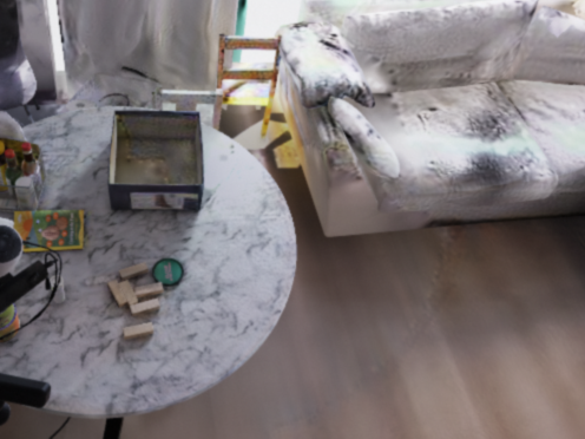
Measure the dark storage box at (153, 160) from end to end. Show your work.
Actual size ≈ 28.0 cm
Edges: (108, 160), (203, 160)
Size in pixels = 203 - 108 = 95 px
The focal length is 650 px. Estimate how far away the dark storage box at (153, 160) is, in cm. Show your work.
Depth = focal length * actual size / size in pixels = 650 * 28.0 / 95 = 191.6 cm
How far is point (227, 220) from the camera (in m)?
1.925
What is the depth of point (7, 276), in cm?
133.5
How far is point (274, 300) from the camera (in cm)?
175.6
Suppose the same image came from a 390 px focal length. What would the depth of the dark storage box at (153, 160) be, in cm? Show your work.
Depth = focal length * actual size / size in pixels = 390 * 28.0 / 95 = 114.9 cm
